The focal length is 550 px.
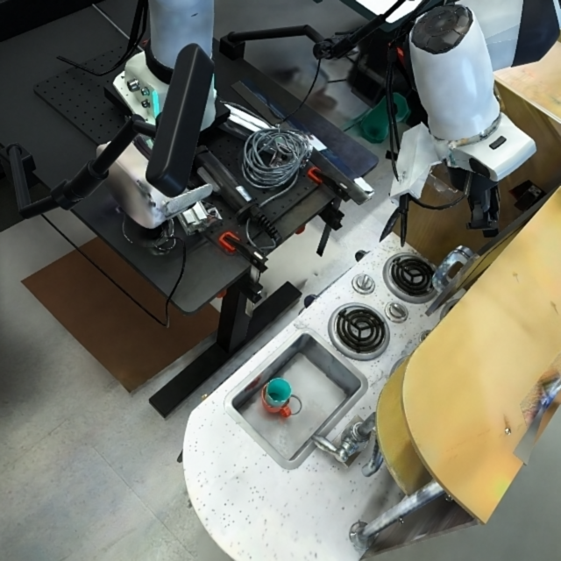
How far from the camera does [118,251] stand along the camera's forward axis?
100.9 cm

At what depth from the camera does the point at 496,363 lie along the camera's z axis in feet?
2.242

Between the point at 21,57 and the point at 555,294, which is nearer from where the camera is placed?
the point at 555,294

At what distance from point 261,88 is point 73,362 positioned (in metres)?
0.937

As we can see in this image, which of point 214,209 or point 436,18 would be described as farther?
point 214,209

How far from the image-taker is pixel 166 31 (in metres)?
0.928

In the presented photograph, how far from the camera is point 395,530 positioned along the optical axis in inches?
33.79

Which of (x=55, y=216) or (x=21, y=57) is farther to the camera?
(x=55, y=216)

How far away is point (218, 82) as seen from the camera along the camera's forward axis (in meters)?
1.306

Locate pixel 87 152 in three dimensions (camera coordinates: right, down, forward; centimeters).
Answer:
(-39.6, -26.1, 112.3)

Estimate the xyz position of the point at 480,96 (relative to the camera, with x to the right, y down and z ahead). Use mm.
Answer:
(230, -211, 631)

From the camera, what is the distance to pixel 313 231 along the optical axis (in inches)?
79.24

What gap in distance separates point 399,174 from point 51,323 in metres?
1.271

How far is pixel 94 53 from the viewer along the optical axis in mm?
1292

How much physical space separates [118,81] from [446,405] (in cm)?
91.8

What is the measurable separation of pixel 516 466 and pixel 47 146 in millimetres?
1012

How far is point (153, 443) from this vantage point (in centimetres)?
151.6
